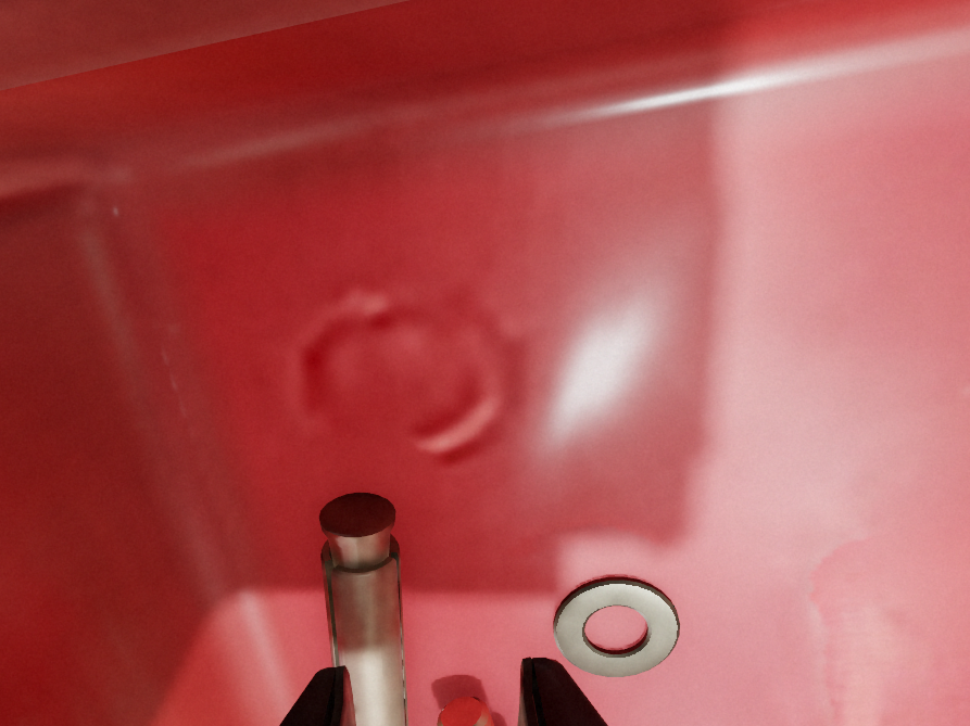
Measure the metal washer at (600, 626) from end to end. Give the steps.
Physical size: about 1.7 cm
Endpoints: (552, 626), (679, 626)
Size in the image = 679 - 552 = 127 px
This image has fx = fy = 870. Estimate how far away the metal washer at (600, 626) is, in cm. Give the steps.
Distance = focal length * physical size / size in the image = 870 * 1.7 / 127 = 11.6 cm
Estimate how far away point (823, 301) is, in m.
0.097
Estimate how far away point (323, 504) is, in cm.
11.3
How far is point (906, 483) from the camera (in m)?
0.105
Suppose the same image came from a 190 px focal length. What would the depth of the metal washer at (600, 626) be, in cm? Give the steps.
Distance = focal length * physical size / size in the image = 190 * 1.7 / 127 = 2.5 cm
